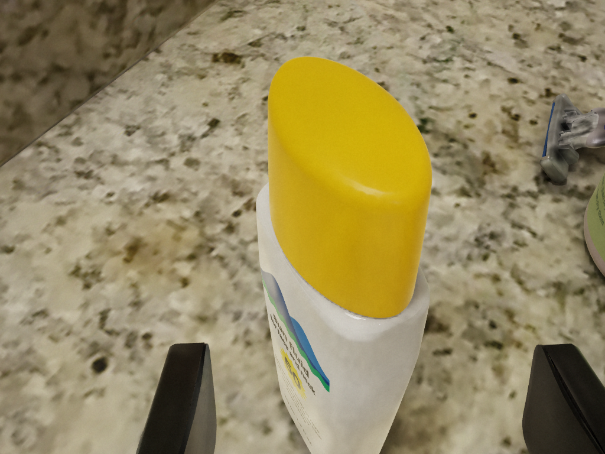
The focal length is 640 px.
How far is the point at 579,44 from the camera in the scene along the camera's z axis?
300mm

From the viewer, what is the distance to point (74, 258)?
0.224 m

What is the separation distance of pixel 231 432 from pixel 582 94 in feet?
0.672

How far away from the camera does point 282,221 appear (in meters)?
0.109

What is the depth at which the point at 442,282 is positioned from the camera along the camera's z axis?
21.7 centimetres

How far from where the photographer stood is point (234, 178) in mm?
247

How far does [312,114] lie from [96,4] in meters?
0.195

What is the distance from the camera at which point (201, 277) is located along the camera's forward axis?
0.219m

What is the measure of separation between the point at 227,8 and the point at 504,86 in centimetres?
13.9

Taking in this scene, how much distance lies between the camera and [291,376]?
0.512 feet

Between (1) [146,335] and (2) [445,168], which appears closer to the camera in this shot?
(1) [146,335]

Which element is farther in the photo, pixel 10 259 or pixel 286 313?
pixel 10 259

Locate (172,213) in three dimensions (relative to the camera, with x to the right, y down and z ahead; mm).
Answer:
(-48, -5, 237)

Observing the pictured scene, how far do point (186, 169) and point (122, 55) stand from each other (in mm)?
70

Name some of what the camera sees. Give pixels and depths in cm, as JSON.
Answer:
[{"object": "razor", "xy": [570, 124], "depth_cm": 24.9}]

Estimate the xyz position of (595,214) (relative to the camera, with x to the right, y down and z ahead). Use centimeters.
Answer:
(9.8, -0.4, 21.4)

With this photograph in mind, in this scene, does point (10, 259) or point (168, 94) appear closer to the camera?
point (10, 259)

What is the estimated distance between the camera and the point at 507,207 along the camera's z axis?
0.238 metres
